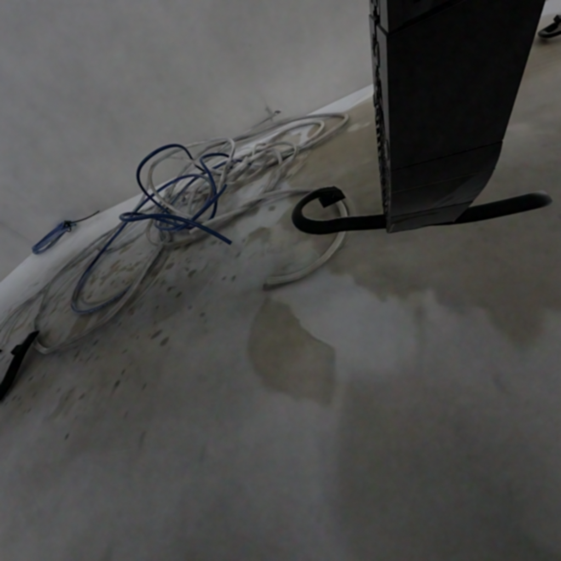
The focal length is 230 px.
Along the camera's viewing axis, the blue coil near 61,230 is 56.7 cm out.
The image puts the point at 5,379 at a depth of 24.0 cm.
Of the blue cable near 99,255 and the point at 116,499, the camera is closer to the point at 116,499.
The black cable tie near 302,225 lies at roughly 12.0 cm from the camera.
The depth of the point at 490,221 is 14.9 cm.
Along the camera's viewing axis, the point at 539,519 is 7.4 cm out.
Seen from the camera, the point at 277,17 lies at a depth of 36.5 cm.
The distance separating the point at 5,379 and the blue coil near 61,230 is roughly 47.7 cm.
